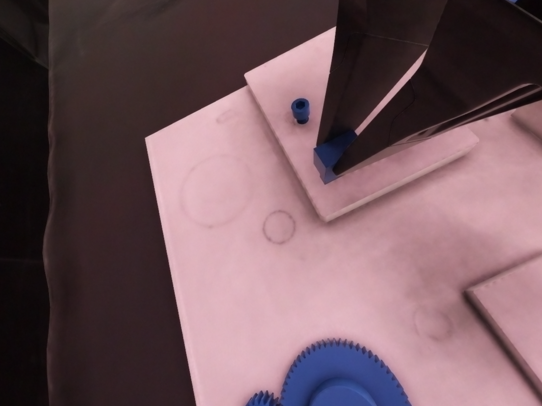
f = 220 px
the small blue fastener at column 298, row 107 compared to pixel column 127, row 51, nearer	small blue fastener at column 298, row 107
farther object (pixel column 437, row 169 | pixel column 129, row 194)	pixel column 129, row 194
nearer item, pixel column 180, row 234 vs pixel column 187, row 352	pixel column 187, row 352
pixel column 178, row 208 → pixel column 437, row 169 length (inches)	7.5
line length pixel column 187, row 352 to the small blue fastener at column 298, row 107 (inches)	6.9
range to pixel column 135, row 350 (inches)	6.2
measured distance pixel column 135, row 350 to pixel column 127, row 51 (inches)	13.5
